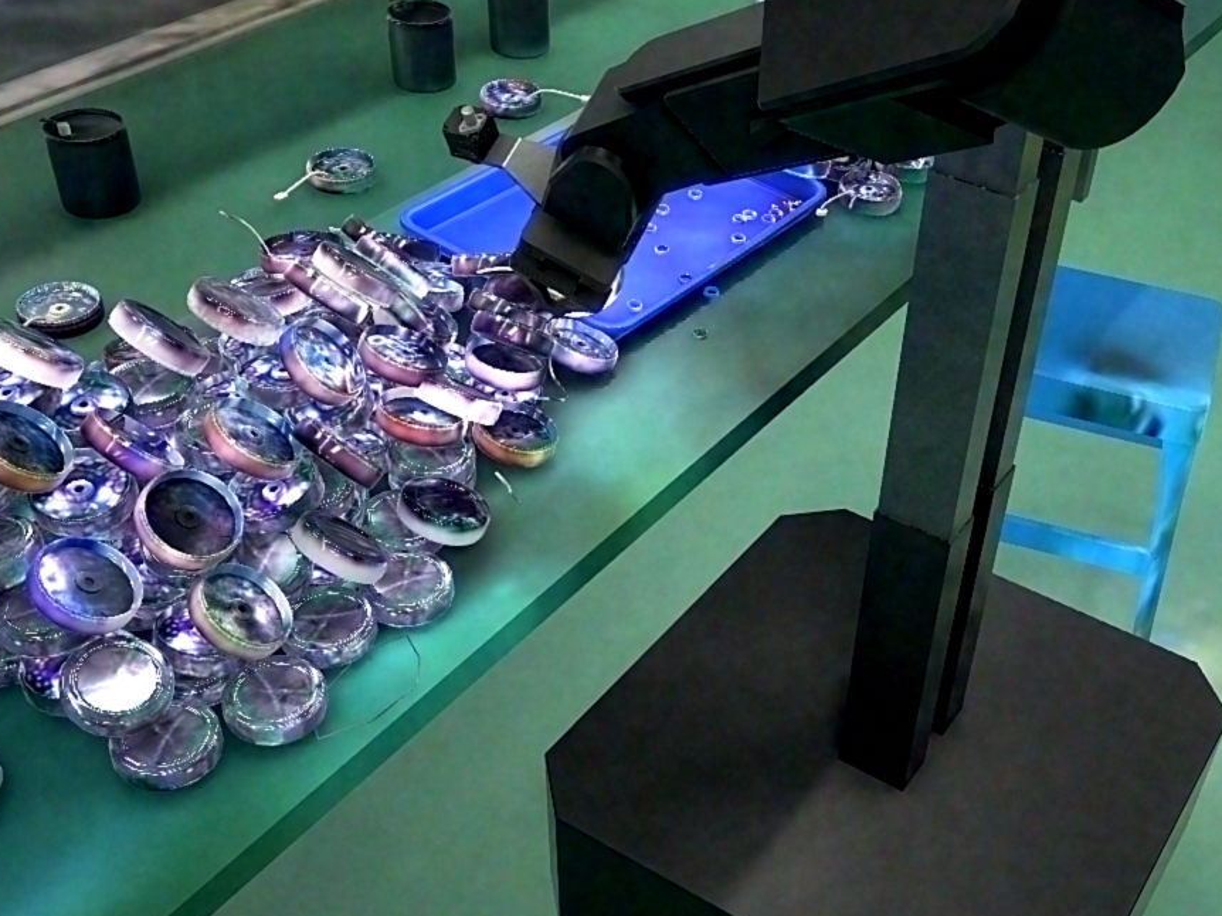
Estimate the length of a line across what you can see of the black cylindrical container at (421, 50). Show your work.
Actual size ≈ 9.9 cm
Edge pixels: (418, 0), (425, 93)
Apparent size = √((425 − 418)² + (93 − 0)²) = 93 px
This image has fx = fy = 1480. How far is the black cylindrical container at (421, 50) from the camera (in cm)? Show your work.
Depth = focal length × actual size / apparent size = 1480 × 9.9 / 93 = 157.5 cm
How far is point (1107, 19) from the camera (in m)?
0.621
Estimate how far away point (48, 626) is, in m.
0.888
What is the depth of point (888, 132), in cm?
72.2
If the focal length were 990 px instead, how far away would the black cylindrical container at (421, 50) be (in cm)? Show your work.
Depth = focal length × actual size / apparent size = 990 × 9.9 / 93 = 105.4 cm
